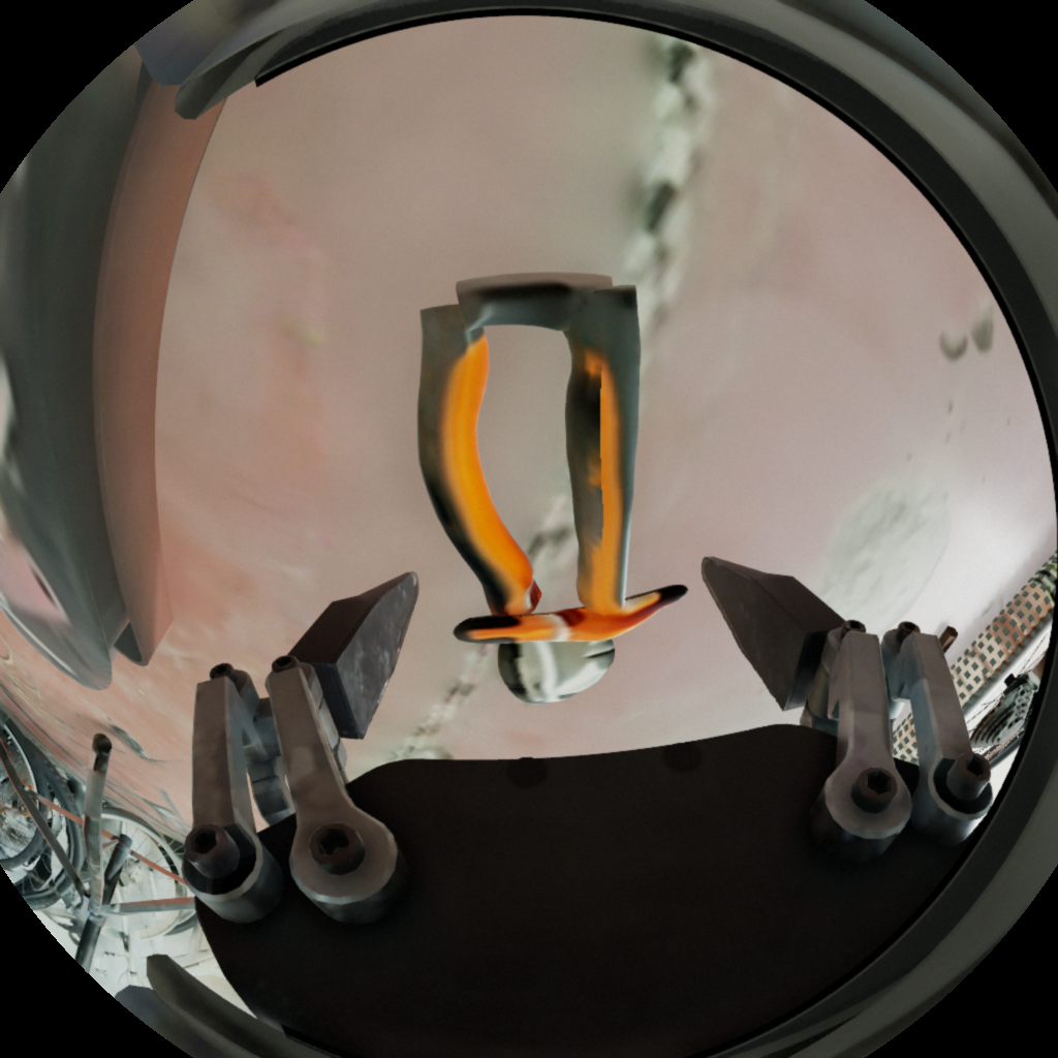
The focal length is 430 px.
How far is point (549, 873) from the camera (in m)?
0.033
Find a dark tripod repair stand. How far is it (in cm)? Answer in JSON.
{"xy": [102, 747], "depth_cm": 29.5}
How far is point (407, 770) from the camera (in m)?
0.048
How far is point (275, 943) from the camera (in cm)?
2.2
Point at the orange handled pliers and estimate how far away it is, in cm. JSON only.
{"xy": [453, 466], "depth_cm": 12.8}
